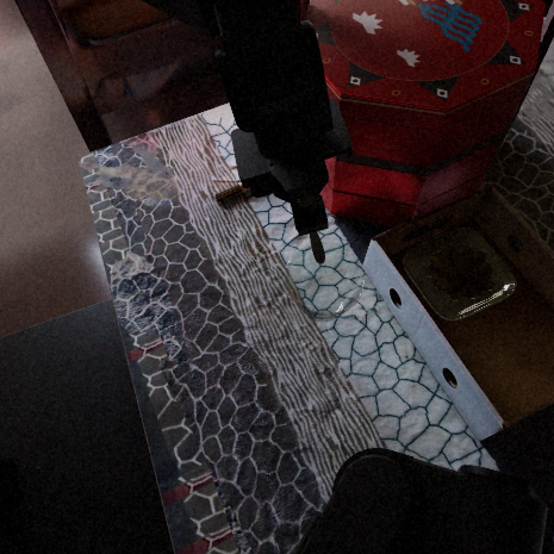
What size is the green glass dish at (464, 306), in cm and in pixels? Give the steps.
True size: about 11.3 cm
Opposite edges: (440, 235), (479, 312)
Size in pixels = sqrt((479 - 440)^2 + (312 - 235)^2) = 86 px
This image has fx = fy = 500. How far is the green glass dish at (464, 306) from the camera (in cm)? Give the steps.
Depth = focal length * true size / size in pixels = 500 * 11.3 / 86 = 65.7 cm
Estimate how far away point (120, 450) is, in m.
0.78
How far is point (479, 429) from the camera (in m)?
0.54
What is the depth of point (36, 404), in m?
0.83
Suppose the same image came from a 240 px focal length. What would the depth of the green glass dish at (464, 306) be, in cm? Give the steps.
Depth = focal length * true size / size in pixels = 240 * 11.3 / 86 = 31.5 cm
